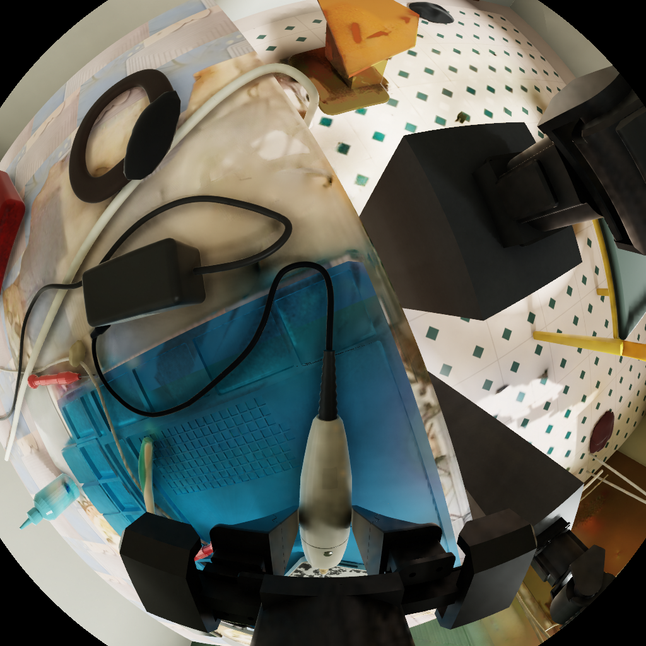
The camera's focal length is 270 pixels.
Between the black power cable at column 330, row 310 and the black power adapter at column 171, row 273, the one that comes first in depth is the black power adapter.
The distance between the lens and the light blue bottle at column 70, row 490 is 156 millimeters.
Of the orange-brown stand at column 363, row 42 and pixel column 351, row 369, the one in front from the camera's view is pixel column 351, row 369.
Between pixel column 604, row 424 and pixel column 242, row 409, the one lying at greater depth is pixel column 604, row 424.
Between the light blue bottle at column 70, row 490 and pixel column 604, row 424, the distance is 2076 millimeters.
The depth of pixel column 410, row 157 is 156 millimeters.
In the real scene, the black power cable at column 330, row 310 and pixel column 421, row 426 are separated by 100 millimeters, point to point.
